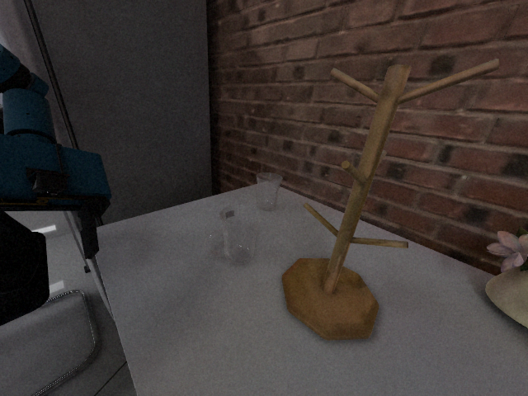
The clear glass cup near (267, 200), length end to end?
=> Roughly 12.3 cm.
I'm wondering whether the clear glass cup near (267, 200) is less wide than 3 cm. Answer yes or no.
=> No.
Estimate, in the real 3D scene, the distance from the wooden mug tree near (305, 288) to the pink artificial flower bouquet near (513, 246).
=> Roughly 34.2 cm.
